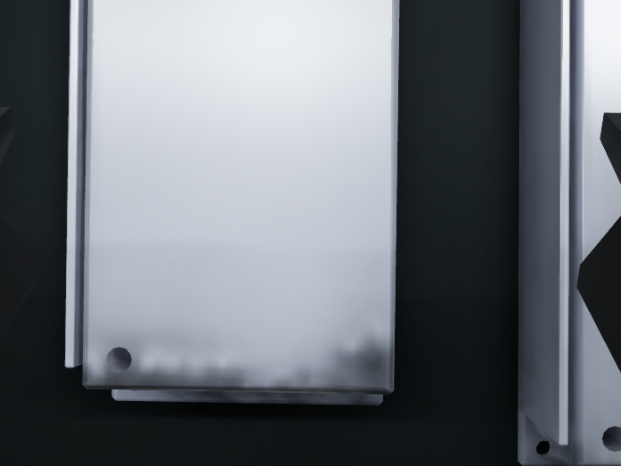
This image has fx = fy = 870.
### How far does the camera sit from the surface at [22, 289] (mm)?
98 millimeters

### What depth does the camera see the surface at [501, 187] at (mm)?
172 millimeters

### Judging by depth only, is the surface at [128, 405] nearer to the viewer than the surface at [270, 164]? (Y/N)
N

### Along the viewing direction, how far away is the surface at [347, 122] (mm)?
141 millimeters

